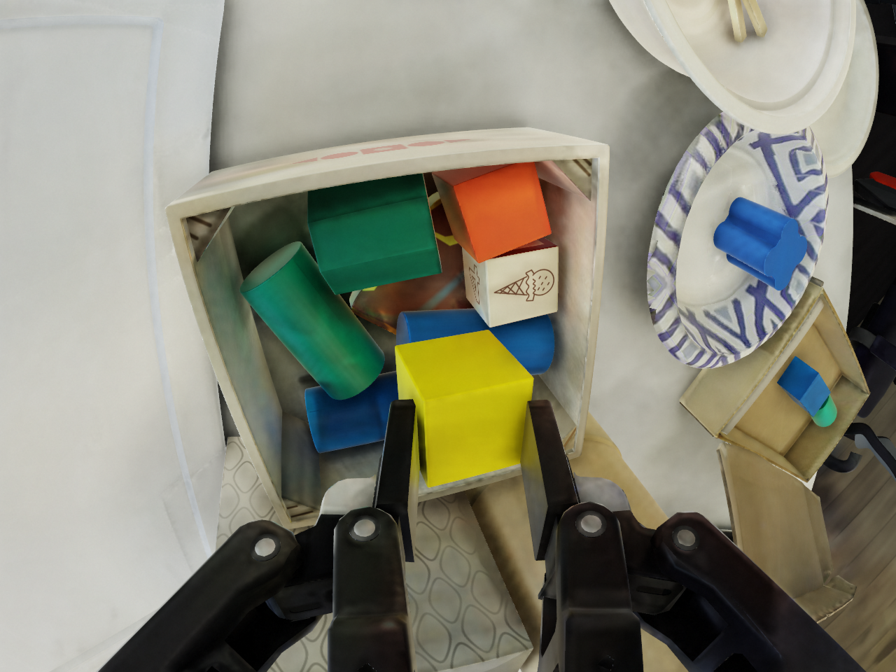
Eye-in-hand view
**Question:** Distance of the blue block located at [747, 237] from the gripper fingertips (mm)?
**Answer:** I estimate 194 millimeters.

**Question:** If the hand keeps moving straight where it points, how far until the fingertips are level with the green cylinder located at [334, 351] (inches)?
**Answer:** About 1.9 inches.

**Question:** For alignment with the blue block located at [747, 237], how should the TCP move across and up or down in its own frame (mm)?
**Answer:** It's 156 millimeters to the right and 23 millimeters up.

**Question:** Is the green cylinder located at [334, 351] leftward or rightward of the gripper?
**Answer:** Pretty sure it's left.

